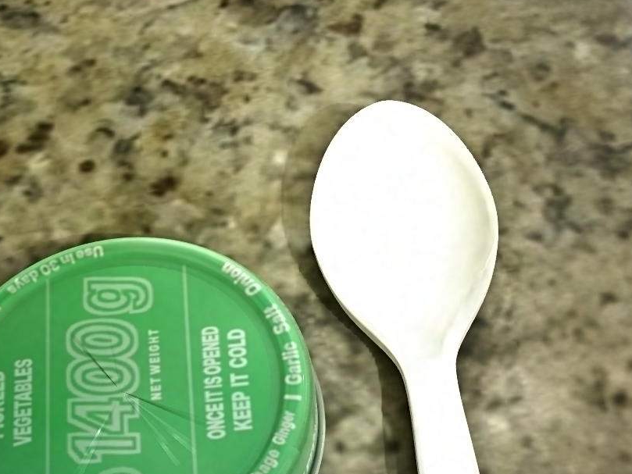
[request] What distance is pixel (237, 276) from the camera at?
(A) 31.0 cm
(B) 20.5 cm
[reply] A
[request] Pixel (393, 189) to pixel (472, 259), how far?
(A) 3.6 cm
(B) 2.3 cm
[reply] B
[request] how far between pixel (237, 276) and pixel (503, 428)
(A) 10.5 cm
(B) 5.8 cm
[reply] B
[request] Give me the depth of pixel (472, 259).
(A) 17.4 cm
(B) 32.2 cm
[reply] B
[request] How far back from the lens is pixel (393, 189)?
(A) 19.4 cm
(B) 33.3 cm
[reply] B
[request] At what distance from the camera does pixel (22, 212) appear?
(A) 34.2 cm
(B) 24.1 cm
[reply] A
